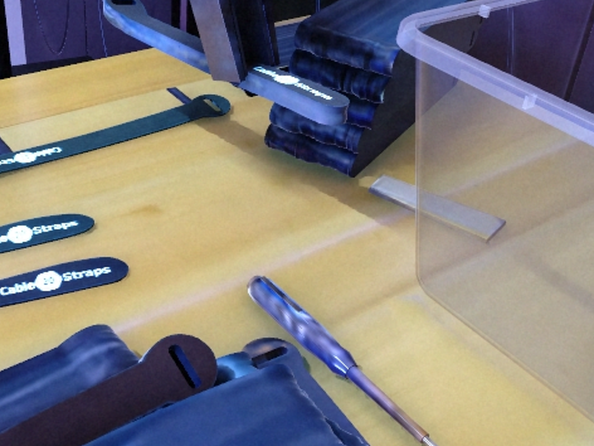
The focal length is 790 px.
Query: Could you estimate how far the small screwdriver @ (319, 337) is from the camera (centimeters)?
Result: The small screwdriver @ (319, 337) sits about 37.7 cm away.
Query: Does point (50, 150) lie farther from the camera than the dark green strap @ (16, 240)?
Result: Yes
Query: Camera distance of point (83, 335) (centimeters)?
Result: That's 34.4 cm.
